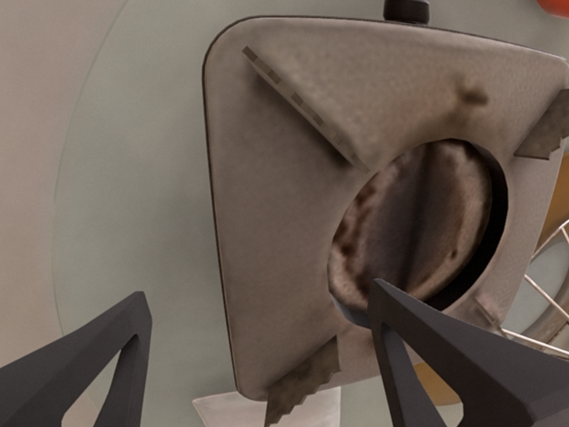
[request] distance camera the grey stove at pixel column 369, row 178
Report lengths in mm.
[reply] 121
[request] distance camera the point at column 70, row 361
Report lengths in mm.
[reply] 61
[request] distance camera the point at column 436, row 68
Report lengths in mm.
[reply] 109
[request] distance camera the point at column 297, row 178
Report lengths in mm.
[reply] 114
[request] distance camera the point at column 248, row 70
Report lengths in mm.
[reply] 96
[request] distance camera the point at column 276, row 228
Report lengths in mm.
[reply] 121
